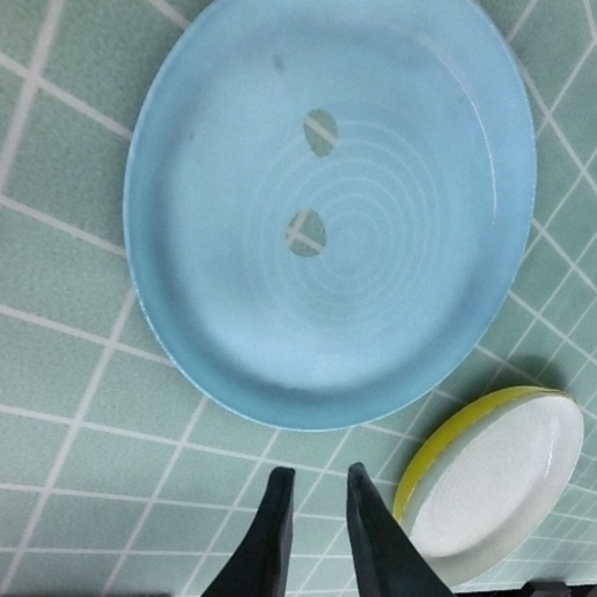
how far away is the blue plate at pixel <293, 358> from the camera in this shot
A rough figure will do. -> roughly 17 cm
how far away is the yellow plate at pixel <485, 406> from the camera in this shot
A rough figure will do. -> roughly 21 cm
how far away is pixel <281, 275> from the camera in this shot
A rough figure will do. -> roughly 15 cm
